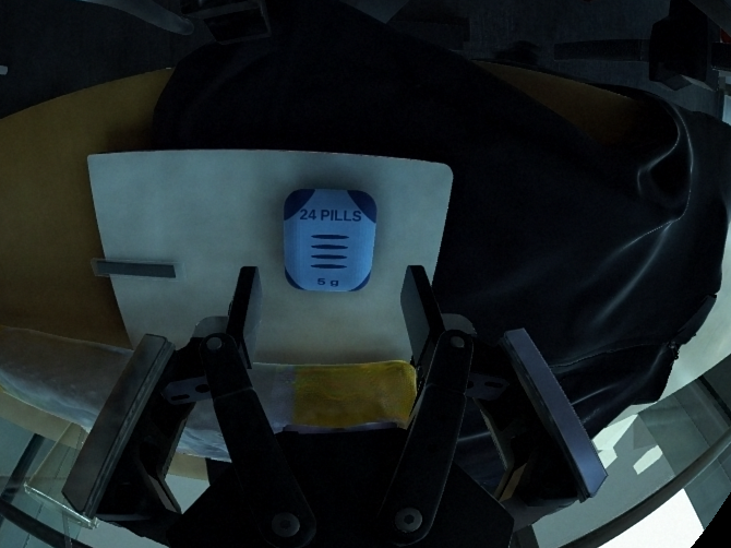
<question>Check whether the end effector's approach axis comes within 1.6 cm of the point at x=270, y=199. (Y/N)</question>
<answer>N.</answer>
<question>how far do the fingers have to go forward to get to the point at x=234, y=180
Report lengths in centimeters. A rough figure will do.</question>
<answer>4 cm.</answer>
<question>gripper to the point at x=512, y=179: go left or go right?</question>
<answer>Right.</answer>
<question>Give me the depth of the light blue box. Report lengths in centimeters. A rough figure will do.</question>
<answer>15 cm.</answer>
